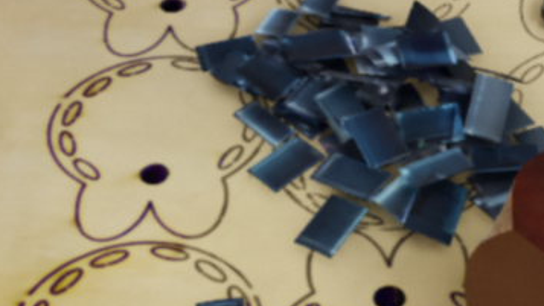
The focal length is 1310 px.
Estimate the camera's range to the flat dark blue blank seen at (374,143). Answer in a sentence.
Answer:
From the viewpoint of this photo, the flat dark blue blank seen at (374,143) is 464 millimeters away.
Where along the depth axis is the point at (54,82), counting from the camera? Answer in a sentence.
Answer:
The depth of the point at (54,82) is 515 millimeters.
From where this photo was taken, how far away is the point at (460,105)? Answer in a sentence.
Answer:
Looking through the camera, the point at (460,105) is about 487 millimeters away.
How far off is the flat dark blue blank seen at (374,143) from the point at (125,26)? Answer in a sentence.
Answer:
The distance from the point at (125,26) to the flat dark blue blank seen at (374,143) is 129 millimeters.
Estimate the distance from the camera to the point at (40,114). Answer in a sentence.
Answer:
The camera is separated from the point at (40,114) by 503 millimeters.
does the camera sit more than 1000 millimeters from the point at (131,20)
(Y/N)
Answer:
N
